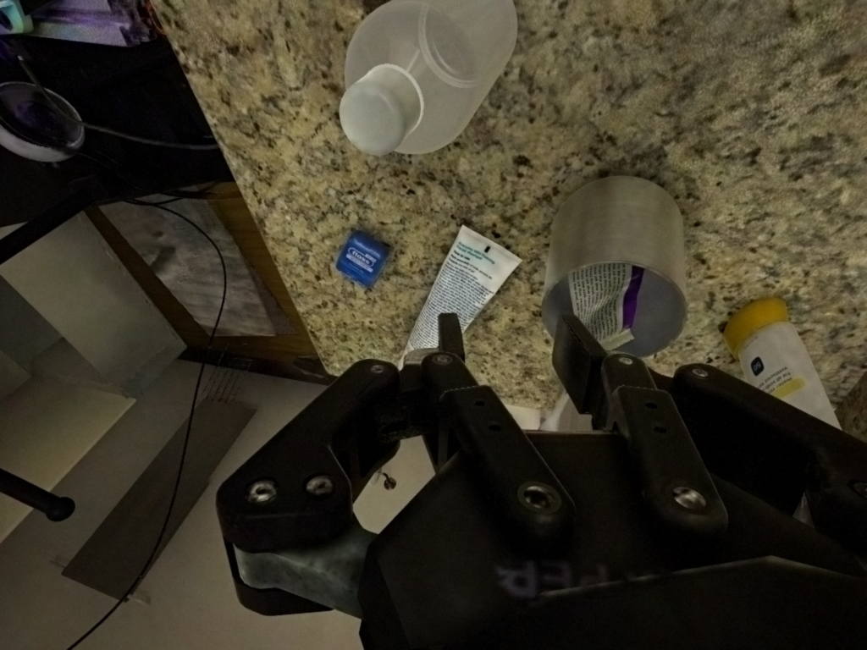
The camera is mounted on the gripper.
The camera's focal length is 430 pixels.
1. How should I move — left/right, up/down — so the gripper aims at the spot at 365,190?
left by 85 mm; up by 29 mm
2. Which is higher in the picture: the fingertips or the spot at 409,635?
the fingertips
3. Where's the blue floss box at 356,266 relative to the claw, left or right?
left
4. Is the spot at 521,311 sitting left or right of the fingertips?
right
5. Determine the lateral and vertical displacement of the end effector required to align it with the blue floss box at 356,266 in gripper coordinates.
left by 100 mm; down by 43 mm
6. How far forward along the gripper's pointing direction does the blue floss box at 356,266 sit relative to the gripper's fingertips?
approximately 252 mm
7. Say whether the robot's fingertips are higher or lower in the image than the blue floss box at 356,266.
lower
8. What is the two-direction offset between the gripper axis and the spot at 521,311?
right by 59 mm; down by 82 mm
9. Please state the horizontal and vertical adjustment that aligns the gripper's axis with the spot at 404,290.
left by 56 mm; down by 74 mm
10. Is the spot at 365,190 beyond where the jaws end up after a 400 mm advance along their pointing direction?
no
